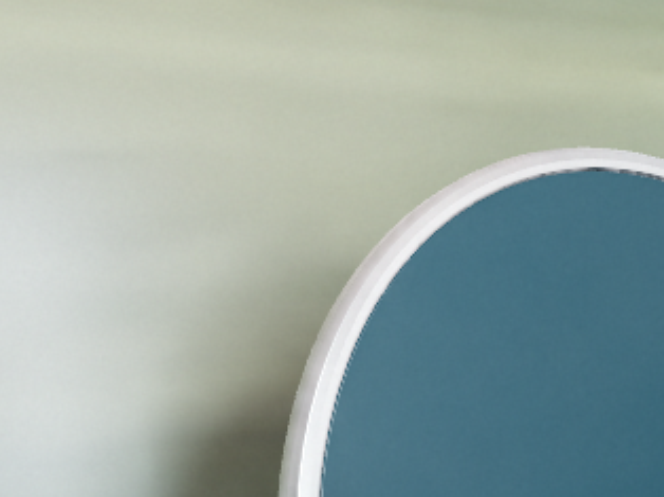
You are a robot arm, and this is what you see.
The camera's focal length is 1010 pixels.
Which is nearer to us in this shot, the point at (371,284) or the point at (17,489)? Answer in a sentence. Comparing the point at (371,284) and the point at (17,489), the smaller distance from the camera belongs to the point at (371,284).
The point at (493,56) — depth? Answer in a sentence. In camera coordinates, the point at (493,56) has a depth of 248 mm.
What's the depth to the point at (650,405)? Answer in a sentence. The camera is separated from the point at (650,405) by 137 mm.
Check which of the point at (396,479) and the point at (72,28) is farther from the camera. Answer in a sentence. Of the point at (396,479) and the point at (72,28), the more distant from the viewpoint is the point at (72,28).
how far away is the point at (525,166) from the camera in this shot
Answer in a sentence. The point at (525,166) is at a depth of 139 mm.
